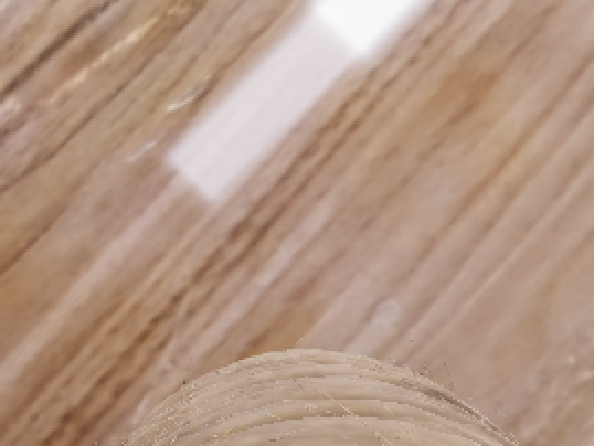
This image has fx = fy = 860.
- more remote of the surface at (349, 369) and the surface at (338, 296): The surface at (338, 296).
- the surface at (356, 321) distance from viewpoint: 20.8 centimeters.
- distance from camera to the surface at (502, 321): 20.6 centimeters.
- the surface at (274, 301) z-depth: 20.9 centimeters.
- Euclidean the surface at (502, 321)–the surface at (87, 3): 12.8 centimeters.
